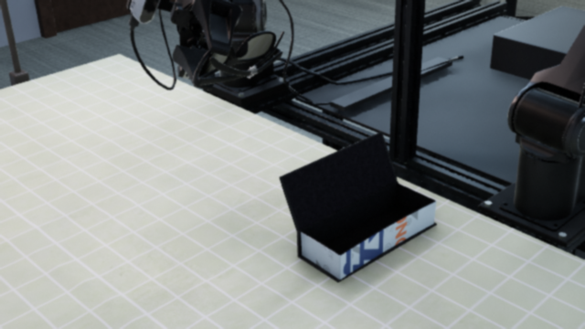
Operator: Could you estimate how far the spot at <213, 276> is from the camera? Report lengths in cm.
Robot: 83.6
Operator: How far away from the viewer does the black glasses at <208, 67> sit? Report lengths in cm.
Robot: 83.2
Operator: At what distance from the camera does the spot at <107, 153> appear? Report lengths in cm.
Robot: 110.4
